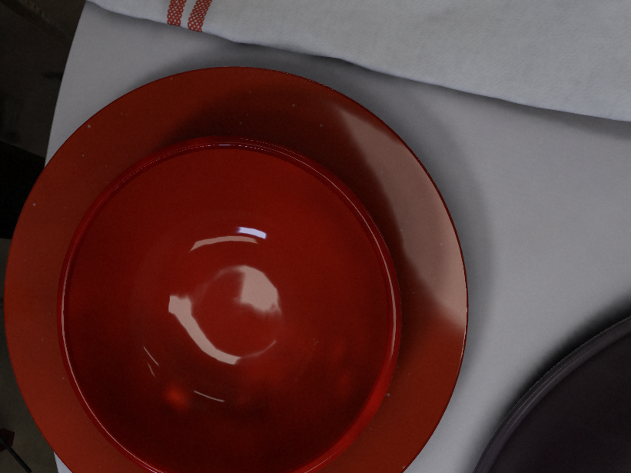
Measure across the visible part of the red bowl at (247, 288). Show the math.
Physical span ≈ 16.3 cm
Opposite edges: (56, 314), (401, 314)
Span in the image = 401 - 56 = 345 px
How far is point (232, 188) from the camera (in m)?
0.23
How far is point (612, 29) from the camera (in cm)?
19.1
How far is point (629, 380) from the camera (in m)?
0.18
